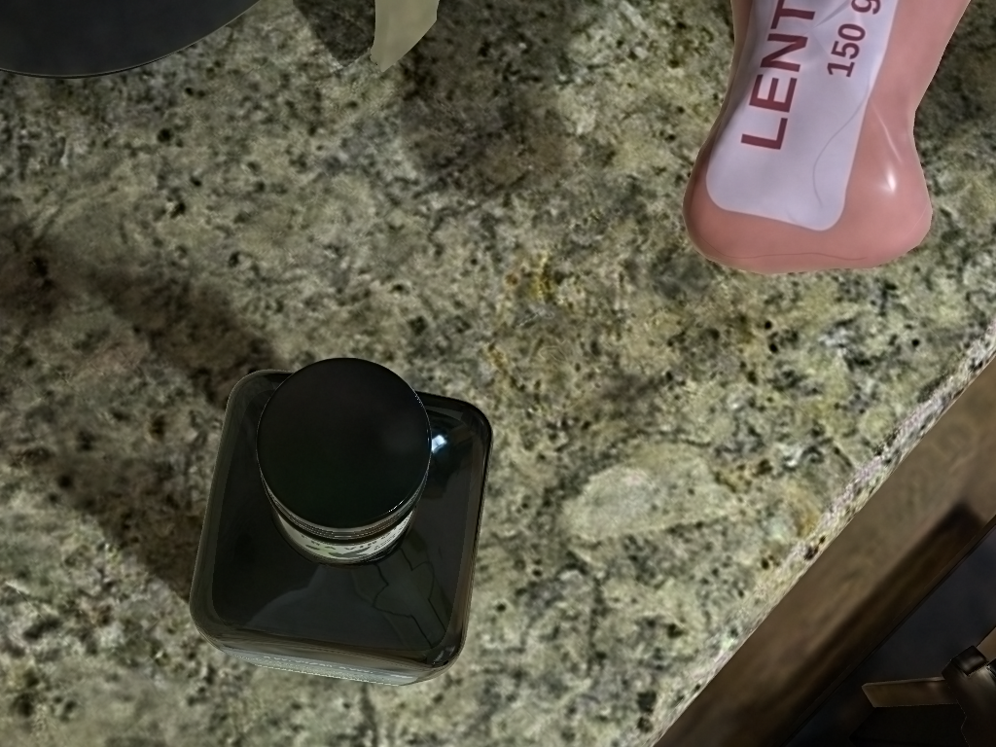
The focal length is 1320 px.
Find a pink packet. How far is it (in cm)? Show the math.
Pixel: (765, 205)
Endpoints: (720, 111), (915, 146)
Size in the image = sqrt((915 - 720)**2 + (146 - 111)**2) = 198 px
Real size ~ 5.6 cm
Depth = focal length * real size / size in the image = 1320 * 5.6 / 198 = 37.3 cm
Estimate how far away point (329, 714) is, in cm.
51.9
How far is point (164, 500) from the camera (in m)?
0.531
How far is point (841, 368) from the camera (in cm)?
57.8
